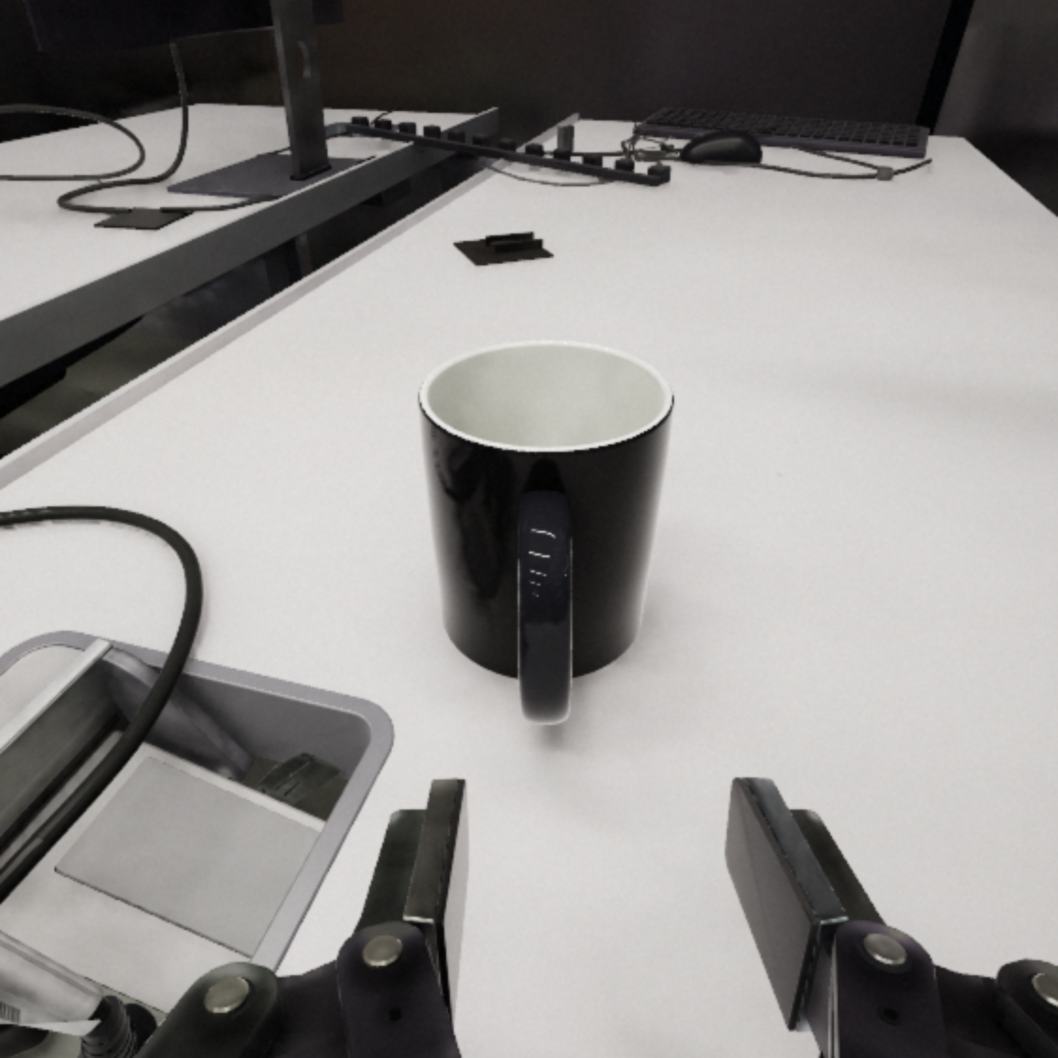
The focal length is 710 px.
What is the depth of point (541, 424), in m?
0.281
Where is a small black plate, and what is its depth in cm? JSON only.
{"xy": [494, 253], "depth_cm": 66.9}
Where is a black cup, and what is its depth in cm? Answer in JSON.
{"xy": [548, 437], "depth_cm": 28.5}
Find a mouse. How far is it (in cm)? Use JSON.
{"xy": [731, 147], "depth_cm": 99.3}
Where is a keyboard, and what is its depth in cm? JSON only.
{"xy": [857, 132], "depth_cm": 113.1}
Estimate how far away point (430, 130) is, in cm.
106.2
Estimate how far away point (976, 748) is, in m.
0.239
